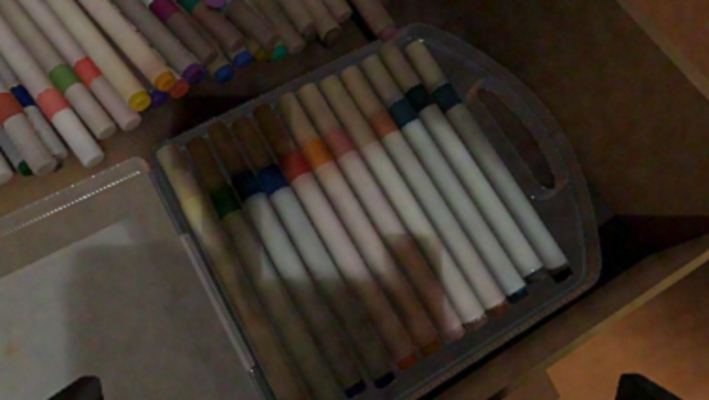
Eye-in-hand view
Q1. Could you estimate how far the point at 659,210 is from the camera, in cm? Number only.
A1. 26.6

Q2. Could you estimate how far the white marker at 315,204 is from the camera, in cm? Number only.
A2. 26.1

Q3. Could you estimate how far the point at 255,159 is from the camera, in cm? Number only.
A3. 26.4

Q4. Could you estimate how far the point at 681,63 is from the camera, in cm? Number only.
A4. 21.6

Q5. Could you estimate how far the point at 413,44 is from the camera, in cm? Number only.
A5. 29.1

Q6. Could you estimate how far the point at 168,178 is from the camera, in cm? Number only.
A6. 25.9

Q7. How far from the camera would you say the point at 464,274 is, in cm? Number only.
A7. 26.5

